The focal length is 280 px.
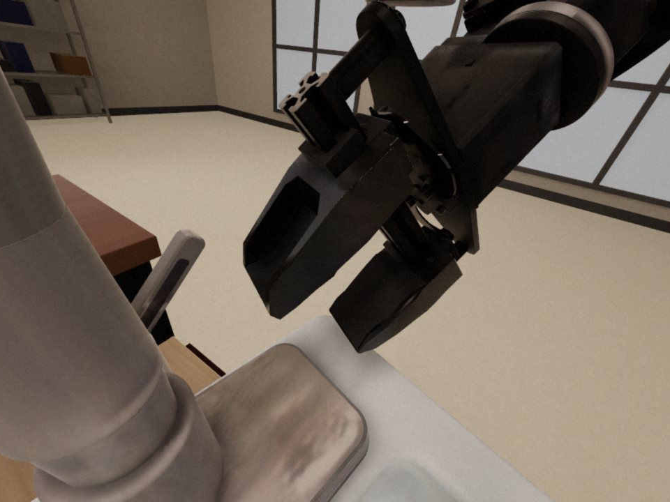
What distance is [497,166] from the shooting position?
0.086 meters

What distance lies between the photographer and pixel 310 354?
135mm

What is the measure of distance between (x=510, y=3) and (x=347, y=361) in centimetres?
15.8

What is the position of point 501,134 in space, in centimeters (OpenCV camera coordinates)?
(4.9, -3.4, 7.9)

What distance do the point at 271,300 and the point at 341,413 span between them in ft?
0.216

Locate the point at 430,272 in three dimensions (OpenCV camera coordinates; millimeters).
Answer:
(35, 7, 98)

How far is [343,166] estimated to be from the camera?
63 millimetres

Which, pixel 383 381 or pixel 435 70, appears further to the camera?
pixel 383 381

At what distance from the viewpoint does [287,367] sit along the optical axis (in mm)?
119

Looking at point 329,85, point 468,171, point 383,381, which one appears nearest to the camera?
point 329,85

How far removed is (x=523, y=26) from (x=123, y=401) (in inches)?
5.04

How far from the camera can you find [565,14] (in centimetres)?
7.1

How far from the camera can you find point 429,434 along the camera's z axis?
110 mm

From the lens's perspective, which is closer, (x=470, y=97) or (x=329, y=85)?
(x=329, y=85)

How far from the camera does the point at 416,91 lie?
0.063 m

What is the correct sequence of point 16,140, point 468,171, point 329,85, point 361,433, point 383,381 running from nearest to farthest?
point 16,140 < point 329,85 < point 468,171 < point 361,433 < point 383,381

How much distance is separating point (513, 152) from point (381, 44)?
0.056m

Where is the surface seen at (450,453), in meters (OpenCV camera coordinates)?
(0.045, 0.077, 0.105)

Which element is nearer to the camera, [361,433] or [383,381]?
[361,433]

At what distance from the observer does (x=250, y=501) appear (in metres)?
0.082

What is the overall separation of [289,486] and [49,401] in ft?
0.253

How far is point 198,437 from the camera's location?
0.218 ft
